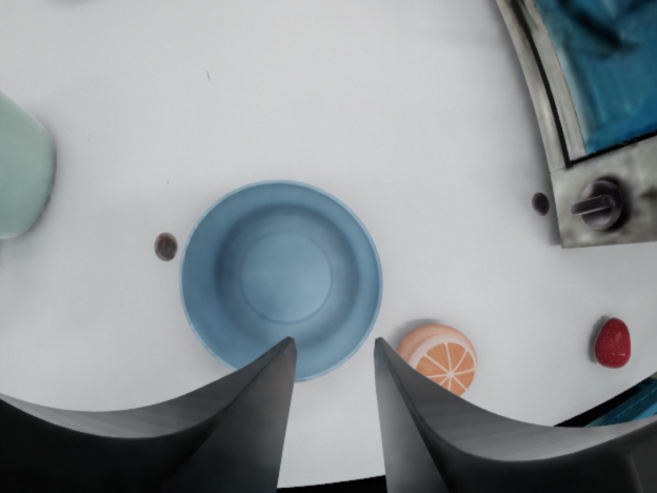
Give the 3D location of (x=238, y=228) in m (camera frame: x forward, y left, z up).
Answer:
(0.221, 0.061, 0.012)

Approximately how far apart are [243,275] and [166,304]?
0.210 feet

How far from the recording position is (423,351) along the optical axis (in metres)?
0.198

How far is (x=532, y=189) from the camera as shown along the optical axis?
24.2cm

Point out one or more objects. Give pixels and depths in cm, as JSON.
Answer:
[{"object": "red strawberry", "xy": [617, 349], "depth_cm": 21.0}, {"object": "blue container", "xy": [287, 282], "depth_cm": 22.3}]

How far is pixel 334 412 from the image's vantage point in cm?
22.5

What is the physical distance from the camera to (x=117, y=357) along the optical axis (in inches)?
8.54

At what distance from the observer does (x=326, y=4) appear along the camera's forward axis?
9.40 inches

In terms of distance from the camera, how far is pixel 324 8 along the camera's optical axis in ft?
0.783

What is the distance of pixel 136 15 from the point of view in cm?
22.9

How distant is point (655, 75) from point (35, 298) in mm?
482

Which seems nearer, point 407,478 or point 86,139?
point 407,478

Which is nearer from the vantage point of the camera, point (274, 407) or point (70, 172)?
point (274, 407)

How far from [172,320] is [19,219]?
0.517 ft

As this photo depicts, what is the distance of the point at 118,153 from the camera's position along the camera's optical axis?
0.224 meters

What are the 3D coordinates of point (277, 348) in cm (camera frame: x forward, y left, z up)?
(10.4, 1.7, -3.3)

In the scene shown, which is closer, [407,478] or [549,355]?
[407,478]

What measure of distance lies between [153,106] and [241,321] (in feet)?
0.592
